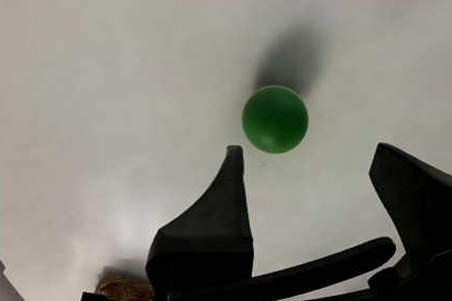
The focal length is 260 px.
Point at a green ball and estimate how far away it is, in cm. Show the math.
Pixel: (275, 125)
Endpoints: (275, 85), (275, 154)
Apparent size = 154 - 85 = 69 px
Physical size ≈ 4.2 cm
Distance = focal length * physical size / apparent size = 260 * 4.2 / 69 = 15.8 cm
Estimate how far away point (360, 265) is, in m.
0.04
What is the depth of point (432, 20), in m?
0.15
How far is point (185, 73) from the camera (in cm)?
17.2
